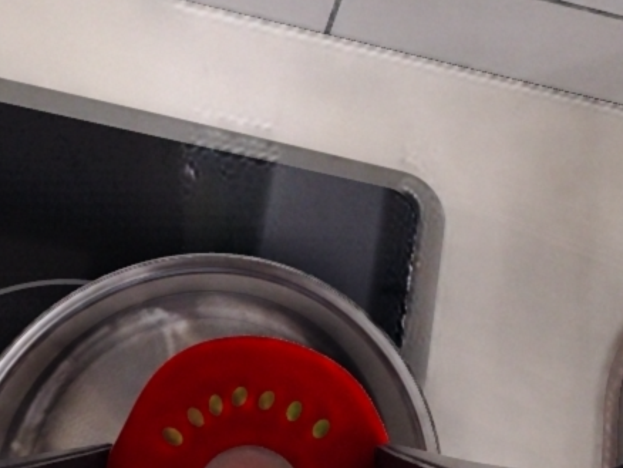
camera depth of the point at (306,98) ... 191mm.
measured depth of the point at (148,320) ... 162mm.
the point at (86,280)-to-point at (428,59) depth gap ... 36mm.
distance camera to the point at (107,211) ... 169mm.
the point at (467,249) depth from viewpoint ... 187mm.
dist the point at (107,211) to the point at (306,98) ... 62mm.
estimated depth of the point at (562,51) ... 187mm.
